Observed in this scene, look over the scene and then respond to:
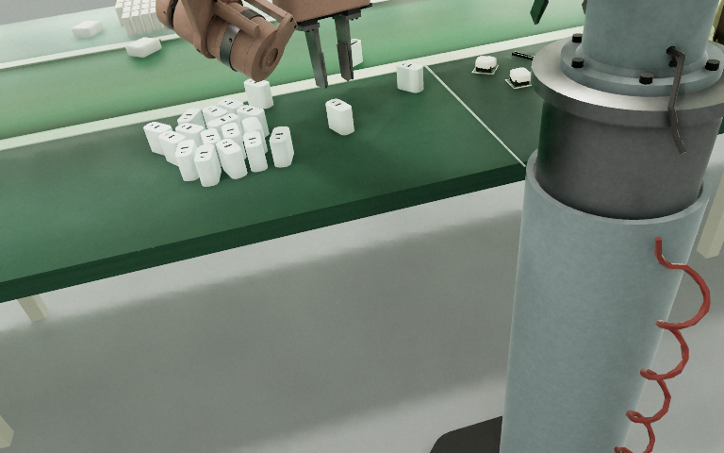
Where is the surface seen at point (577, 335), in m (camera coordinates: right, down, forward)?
(0.238, 0.120, 0.617)

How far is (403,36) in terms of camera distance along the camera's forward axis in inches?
46.49

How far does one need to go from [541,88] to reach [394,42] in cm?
70.7

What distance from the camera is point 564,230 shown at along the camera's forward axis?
0.551m

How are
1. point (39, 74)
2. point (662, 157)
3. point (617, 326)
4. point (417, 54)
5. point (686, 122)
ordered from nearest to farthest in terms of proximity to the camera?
point (686, 122), point (662, 157), point (617, 326), point (417, 54), point (39, 74)

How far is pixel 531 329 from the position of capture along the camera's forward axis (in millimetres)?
669

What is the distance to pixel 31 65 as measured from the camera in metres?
1.269

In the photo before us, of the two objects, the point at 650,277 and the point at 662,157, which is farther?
the point at 650,277

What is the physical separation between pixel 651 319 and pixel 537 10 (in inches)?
20.64

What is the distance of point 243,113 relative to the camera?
864 millimetres

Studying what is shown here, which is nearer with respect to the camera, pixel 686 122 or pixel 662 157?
pixel 686 122

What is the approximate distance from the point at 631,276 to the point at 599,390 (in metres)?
0.185

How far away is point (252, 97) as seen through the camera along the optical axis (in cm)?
96.4

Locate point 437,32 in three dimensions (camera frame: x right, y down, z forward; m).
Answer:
(0.160, -0.409, 1.179)

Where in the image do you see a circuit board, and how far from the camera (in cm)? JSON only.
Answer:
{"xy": [489, 64], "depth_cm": 97.3}

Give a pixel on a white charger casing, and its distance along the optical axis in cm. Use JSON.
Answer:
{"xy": [337, 118], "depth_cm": 84.8}

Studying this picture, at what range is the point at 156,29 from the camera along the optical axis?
136.8 cm

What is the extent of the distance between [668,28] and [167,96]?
0.866 meters

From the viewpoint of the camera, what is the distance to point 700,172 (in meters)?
0.509
